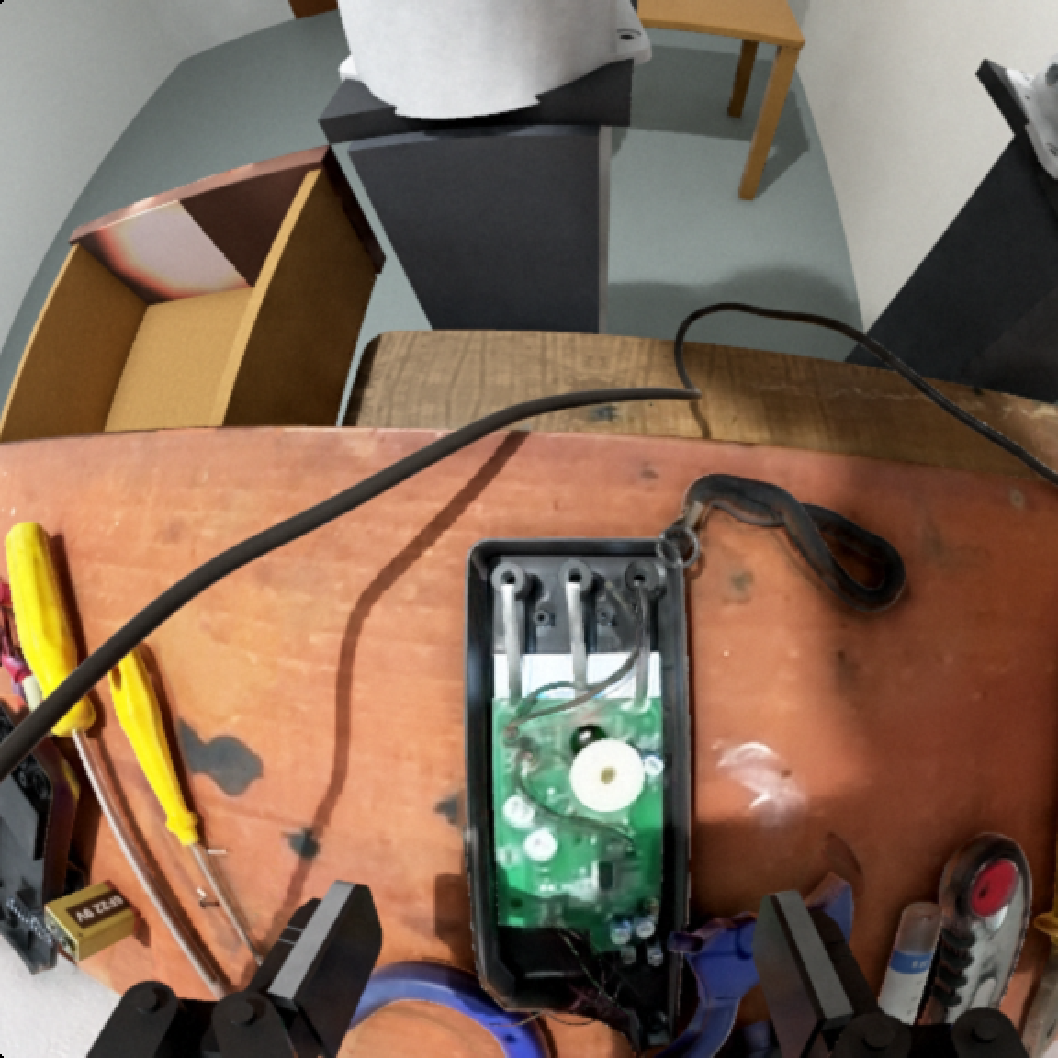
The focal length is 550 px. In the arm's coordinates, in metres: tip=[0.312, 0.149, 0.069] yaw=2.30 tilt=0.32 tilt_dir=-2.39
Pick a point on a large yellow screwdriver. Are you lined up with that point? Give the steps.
Large yellow screwdriver: pixel (43, 652)
Spot straight below the gripper: (574, 838)
Error right in the image ≈ -0.235 m
Error up in the image ≈ 0.040 m
Image right, in the arm's axes = (cos(yaw), sin(yaw)) = (cos(2.30), sin(2.30)) = (-0.666, 0.746)
Image up, in the arm's axes = (-sin(yaw), cos(yaw)) = (-0.746, -0.666)
Move = error right * image right + error up * image up = -0.235 * (-0.666, 0.746) + 0.040 * (-0.746, -0.666) = (0.127, -0.202) m
New position = tip + move = (0.312, 0.149) + (0.127, -0.202) = (0.439, -0.053) m
Length of the move = sqrt(0.127^2 + (-0.202)^2) = 0.239 m
Lined up (within 0.02 m)? 0.239 >= 0.02, so no
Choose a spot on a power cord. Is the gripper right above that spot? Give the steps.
Power cord: pixel (324, 511)
Spot straight below the gripper: (574, 838)
Error right in the image ≈ -0.066 m
Error up in the image ≈ 0.095 m
Image right, in the arm's axes = (cos(yaw), sin(yaw)) = (cos(2.30), sin(2.30)) = (-0.666, 0.746)
Image up, in the arm's axes = (-sin(yaw), cos(yaw)) = (-0.746, -0.666)
Move = error right * image right + error up * image up = -0.066 * (-0.666, 0.746) + 0.095 * (-0.746, -0.666) = (-0.027, -0.113) m
New position = tip + move = (0.312, 0.149) + (-0.027, -0.113) = (0.285, 0.036) m
Length of the move = sqrt((-0.027)^2 + (-0.113)^2) = 0.116 m
Lined up (within 0.02 m)? 0.116 >= 0.02, so no
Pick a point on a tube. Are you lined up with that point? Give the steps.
Tube: pixel (915, 943)
Spot straight below the gripper: (574, 838)
Error right in the image ≈ 0.124 m
Error up in the image ≈ -0.057 m
Image right, in the arm's axes = (cos(yaw), sin(yaw)) = (cos(2.30), sin(2.30)) = (-0.666, 0.746)
Image up, in the arm's axes = (-sin(yaw), cos(yaw)) = (-0.746, -0.666)
Move = error right * image right + error up * image up = 0.124 * (-0.666, 0.746) + (-0.057) * (-0.746, -0.666) = (-0.040, 0.130) m
New position = tip + move = (0.312, 0.149) + (-0.040, 0.130) = (0.272, 0.279) m
Length of the move = sqrt((-0.040)^2 + 0.130^2) = 0.136 m
Lined up (within 0.02 m)? 0.136 >= 0.02, so no
